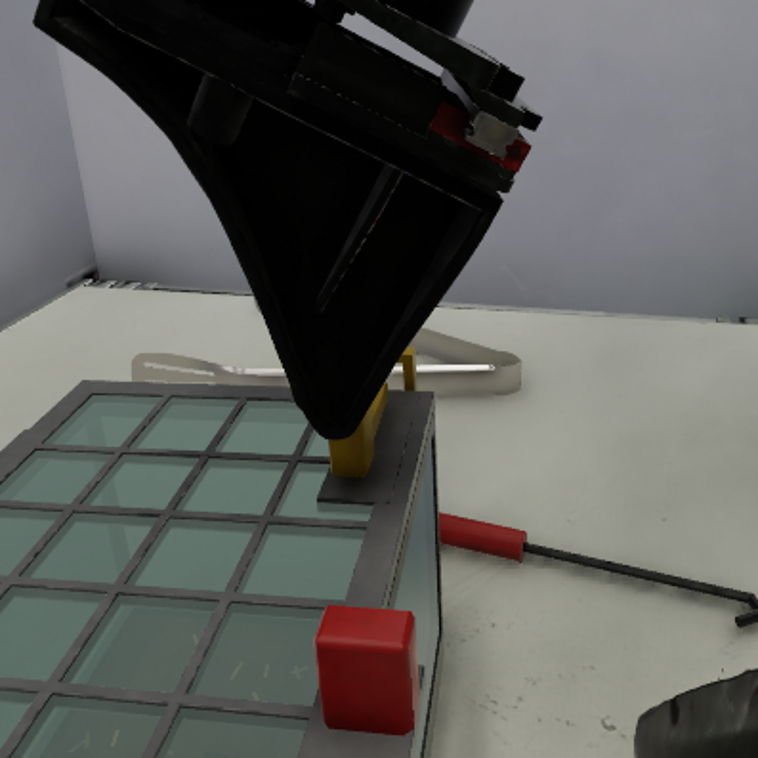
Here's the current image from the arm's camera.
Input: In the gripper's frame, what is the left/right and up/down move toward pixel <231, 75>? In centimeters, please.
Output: Move the gripper 2 centimeters left and 8 centimeters up.
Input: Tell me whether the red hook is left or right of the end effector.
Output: That's right.
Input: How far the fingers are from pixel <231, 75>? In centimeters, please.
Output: The gap is 11 centimeters.
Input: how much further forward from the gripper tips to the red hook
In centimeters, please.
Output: Roughly 29 centimeters ahead of the tips.
